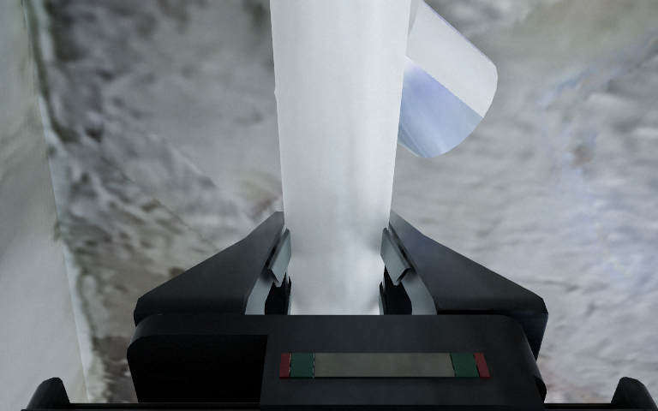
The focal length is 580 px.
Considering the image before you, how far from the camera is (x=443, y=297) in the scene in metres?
0.108

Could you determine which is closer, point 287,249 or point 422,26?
point 287,249

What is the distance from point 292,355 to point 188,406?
0.019 metres

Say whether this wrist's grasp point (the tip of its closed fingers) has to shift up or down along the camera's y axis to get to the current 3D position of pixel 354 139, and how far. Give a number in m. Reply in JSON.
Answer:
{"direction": "up", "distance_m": 0.023}

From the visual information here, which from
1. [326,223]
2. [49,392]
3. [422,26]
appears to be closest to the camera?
[49,392]

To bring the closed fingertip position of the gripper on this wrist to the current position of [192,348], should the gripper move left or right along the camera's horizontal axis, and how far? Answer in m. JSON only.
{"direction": "left", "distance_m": 0.026}

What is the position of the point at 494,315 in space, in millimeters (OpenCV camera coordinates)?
(30, 20, 103)

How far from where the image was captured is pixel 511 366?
0.093 meters

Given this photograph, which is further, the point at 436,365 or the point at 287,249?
the point at 287,249

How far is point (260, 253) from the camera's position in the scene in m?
0.134

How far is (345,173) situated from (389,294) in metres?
0.050

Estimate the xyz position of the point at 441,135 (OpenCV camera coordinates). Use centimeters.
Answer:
(3.9, -2.4, 20.0)

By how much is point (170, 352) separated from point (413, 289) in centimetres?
5.3

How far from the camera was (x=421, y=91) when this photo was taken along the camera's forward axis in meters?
0.187

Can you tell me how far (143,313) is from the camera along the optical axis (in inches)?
4.14

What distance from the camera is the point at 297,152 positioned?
133mm

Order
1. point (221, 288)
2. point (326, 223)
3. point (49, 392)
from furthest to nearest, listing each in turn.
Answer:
point (326, 223) → point (221, 288) → point (49, 392)

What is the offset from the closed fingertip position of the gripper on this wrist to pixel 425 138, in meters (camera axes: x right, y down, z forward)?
(0.031, -0.032, 0.017)

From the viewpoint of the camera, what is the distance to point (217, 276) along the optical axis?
0.390 feet

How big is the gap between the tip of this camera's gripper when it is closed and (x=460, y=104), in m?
0.060

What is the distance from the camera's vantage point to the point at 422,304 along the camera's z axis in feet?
0.386

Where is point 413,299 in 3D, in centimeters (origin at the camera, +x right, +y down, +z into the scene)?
(1.9, 2.1, 12.7)

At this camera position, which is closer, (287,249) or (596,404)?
(596,404)

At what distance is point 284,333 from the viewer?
0.326 ft

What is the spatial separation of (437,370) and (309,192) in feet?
0.194

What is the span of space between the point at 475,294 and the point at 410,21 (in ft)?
0.347

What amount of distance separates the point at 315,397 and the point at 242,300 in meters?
0.027
